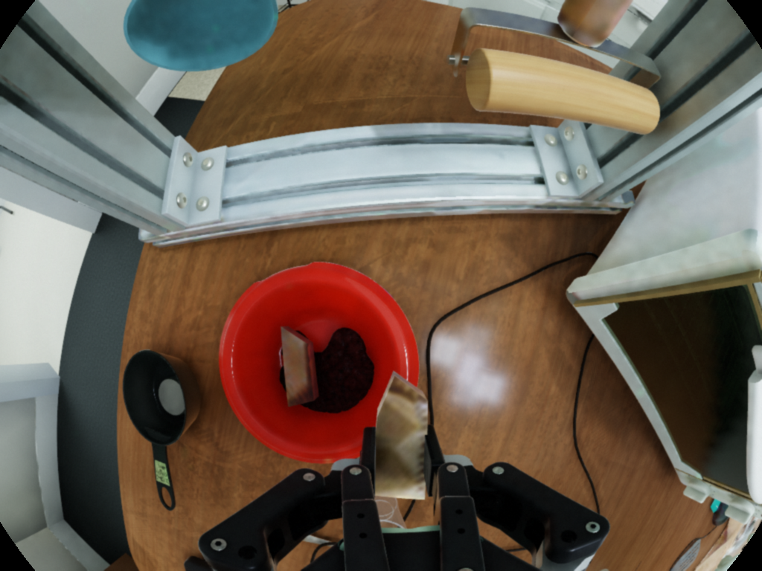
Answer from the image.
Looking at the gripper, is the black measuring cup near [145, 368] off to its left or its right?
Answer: left
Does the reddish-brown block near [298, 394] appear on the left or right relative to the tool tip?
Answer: left
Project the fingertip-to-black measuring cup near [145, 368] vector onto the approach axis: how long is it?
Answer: 7.9 centimeters
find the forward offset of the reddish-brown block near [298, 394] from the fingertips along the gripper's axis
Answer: 6.8 centimeters
